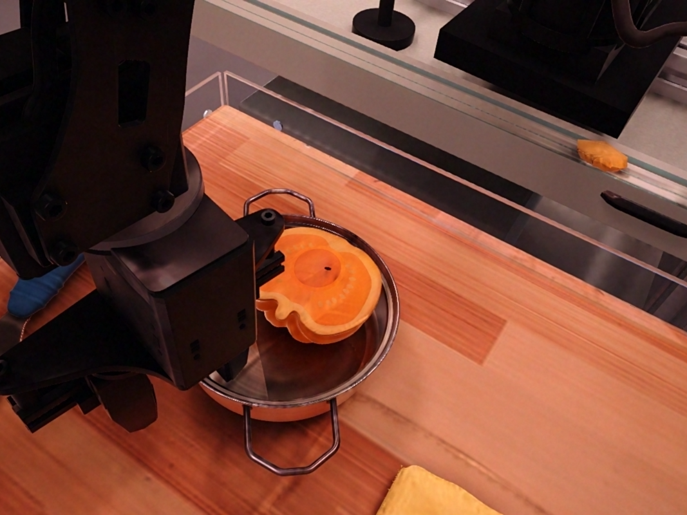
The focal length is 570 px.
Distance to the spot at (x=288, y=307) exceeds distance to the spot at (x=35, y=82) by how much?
13.8 cm.
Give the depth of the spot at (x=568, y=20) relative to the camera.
37.8 cm.
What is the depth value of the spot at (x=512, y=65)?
41.2 cm.
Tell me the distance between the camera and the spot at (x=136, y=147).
11.4 cm.
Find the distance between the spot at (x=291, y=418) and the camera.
23.4 cm.
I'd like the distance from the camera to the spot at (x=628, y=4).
33.4 cm.
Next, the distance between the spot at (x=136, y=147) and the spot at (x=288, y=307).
13.6 cm.
